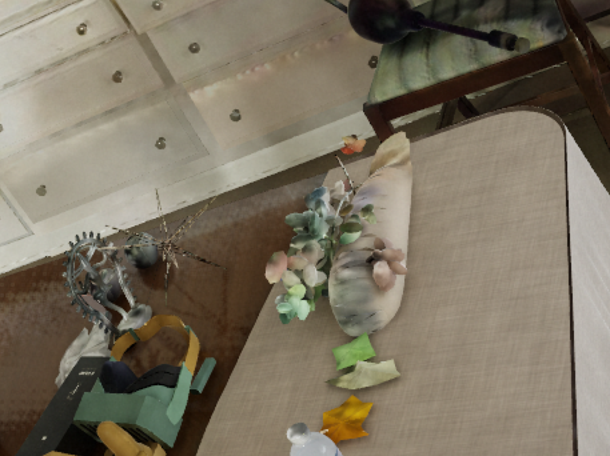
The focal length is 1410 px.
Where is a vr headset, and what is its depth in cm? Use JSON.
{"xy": [132, 403], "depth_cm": 222.1}
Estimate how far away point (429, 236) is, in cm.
230.5
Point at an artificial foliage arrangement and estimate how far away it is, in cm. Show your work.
Location: (371, 268)
Opposite edges: (293, 229), (408, 236)
Span in the image = √((408 - 293)² + (236 - 229)²) = 115 px
Physical span ≈ 19.7 cm
Distance from the camera = focal length × physical span / span in the image = 1410 × 19.7 / 115 = 241.5 cm
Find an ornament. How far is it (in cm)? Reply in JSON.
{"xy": [138, 320], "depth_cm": 252.3}
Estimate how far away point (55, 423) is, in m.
2.339
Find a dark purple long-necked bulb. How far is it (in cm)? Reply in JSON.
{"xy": [373, 14], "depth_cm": 349.2}
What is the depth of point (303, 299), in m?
2.269
